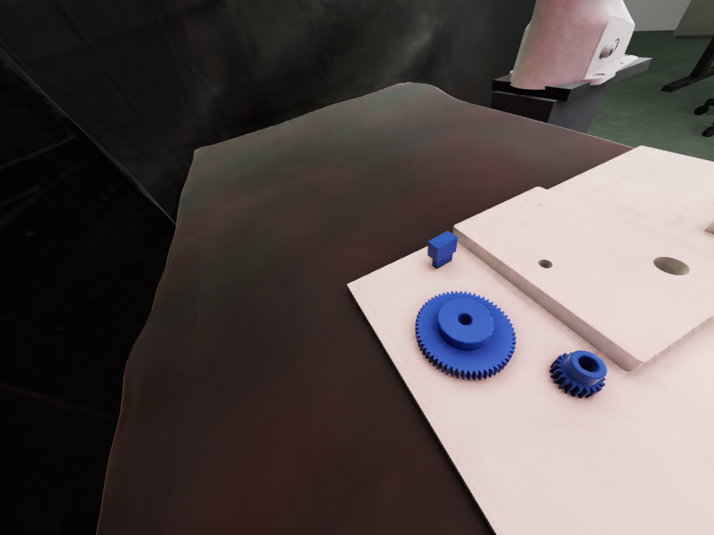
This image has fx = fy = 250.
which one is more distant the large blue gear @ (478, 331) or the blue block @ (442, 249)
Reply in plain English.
The blue block is the farther one.
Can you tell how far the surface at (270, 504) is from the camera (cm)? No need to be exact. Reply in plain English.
About 14 cm.
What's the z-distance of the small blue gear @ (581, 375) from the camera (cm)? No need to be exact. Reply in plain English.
Roughly 13 cm from the viewpoint.
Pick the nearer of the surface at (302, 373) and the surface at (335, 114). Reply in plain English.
The nearer one is the surface at (302, 373).
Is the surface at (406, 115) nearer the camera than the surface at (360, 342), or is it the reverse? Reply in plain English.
Going with the surface at (360, 342).
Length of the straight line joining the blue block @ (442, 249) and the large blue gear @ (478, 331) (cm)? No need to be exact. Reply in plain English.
It's about 7 cm.
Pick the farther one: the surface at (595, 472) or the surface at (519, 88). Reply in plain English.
The surface at (519, 88) is more distant.
